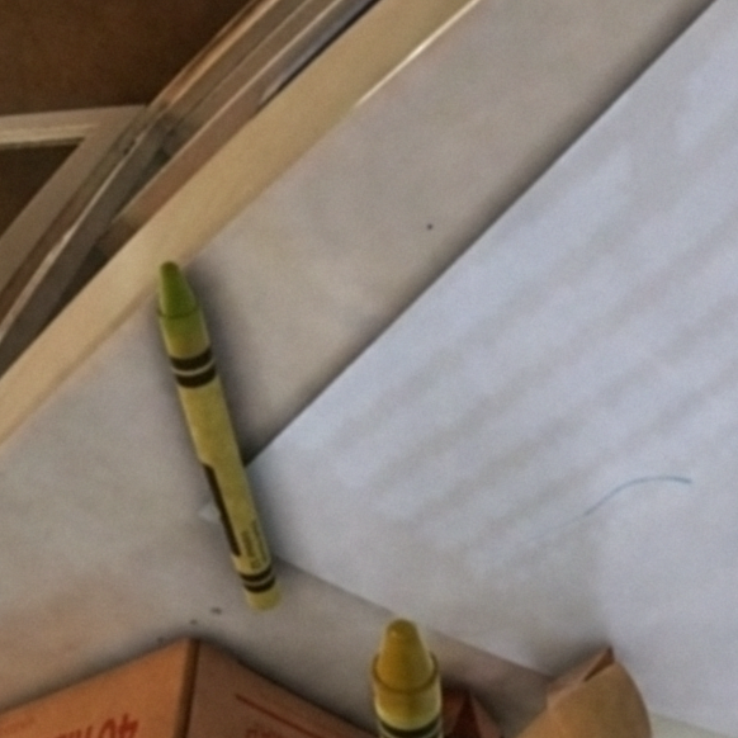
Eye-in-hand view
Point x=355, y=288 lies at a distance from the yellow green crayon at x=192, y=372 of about 0.034 metres.
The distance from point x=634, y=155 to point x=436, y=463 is 0.076 metres.
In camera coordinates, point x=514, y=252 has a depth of 0.139 metres.
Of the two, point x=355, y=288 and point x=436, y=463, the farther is point x=436, y=463.
